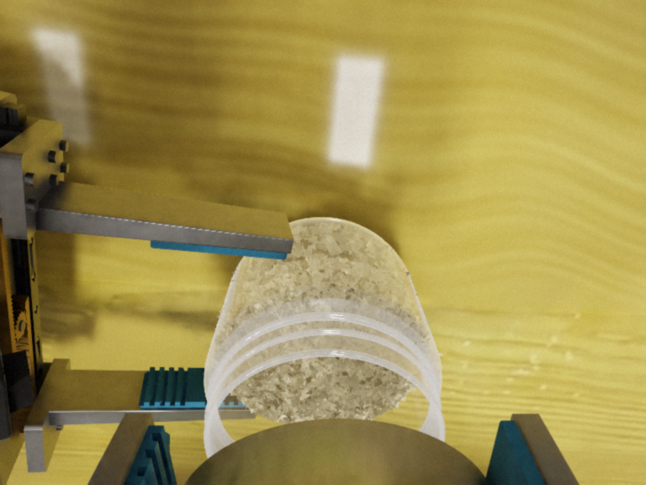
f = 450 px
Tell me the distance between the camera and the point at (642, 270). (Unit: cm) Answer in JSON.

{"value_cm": 23}

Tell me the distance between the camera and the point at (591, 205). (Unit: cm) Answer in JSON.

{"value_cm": 21}

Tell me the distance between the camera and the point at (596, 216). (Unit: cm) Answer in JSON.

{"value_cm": 21}

